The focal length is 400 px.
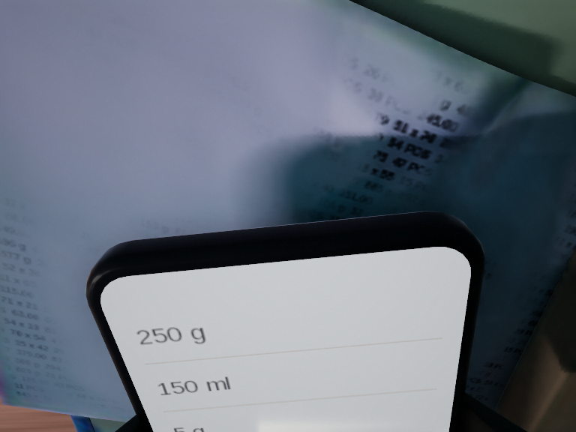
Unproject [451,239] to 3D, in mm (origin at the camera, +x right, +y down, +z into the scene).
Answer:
(29, 4, 69)

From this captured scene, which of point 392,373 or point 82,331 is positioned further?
point 82,331

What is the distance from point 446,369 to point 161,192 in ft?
0.252

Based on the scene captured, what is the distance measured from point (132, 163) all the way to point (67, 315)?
0.055 m

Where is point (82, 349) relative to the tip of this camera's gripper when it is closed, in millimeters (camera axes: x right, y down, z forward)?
(-68, -12, 20)

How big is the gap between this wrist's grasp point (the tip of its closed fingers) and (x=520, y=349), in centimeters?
7.8

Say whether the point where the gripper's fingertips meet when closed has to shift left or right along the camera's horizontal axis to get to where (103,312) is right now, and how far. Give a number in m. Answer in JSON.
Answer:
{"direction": "left", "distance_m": 0.039}

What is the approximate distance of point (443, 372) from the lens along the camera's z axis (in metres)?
0.084

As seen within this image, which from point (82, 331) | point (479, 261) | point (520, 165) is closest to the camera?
point (479, 261)

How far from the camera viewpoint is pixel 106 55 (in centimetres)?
8.1

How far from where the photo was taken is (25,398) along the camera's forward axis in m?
0.134

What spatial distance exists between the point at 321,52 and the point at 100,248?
7.5 centimetres

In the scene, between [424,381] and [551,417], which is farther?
[551,417]

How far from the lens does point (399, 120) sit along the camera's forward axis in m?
0.087

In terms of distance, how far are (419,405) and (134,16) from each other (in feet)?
0.335

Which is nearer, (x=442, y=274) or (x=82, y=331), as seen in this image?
(x=442, y=274)

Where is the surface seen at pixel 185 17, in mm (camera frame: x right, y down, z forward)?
(-20, -39, 78)

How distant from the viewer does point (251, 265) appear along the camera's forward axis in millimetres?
71

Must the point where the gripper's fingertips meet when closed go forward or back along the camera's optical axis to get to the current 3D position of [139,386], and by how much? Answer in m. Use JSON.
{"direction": "back", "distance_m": 0.018}

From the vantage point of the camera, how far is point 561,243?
11.0cm

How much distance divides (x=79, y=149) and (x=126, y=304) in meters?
0.041

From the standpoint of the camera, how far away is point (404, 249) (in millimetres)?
70

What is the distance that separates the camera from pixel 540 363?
0.401 feet

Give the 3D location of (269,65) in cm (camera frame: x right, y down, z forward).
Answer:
(-0.4, -3.2, 8.3)

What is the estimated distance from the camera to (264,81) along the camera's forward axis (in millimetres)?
85

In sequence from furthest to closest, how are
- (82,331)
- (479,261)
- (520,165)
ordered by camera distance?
(82,331) → (520,165) → (479,261)
